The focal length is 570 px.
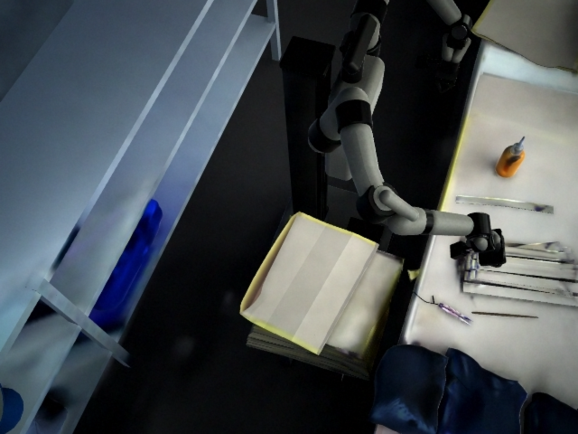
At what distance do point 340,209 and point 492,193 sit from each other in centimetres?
76.1

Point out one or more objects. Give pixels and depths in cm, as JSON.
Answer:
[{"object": "long flat strip", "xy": [508, 268], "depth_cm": 170.1}, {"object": "flat rectangular sheet", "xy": [302, 280], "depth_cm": 182.6}]

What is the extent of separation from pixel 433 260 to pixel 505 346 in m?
0.318

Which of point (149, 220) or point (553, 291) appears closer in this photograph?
point (553, 291)

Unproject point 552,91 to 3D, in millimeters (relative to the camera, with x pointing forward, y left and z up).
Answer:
(2039, -943, 448)

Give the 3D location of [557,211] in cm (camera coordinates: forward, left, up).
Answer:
(181.5, -85.6, 1.9)

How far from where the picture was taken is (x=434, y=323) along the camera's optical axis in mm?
1663

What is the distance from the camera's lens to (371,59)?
5.127ft

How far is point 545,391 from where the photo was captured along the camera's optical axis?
5.114 feet

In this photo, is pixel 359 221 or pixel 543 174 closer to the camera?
pixel 543 174

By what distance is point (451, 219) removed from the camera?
54.52 inches

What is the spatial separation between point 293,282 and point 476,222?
2.103 feet

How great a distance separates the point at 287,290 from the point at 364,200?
0.582 m

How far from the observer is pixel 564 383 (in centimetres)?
156.7

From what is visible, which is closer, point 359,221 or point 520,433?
point 520,433

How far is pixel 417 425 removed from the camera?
148.3 centimetres

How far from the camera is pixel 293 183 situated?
2.063 m

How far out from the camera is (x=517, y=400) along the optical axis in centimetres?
148.2
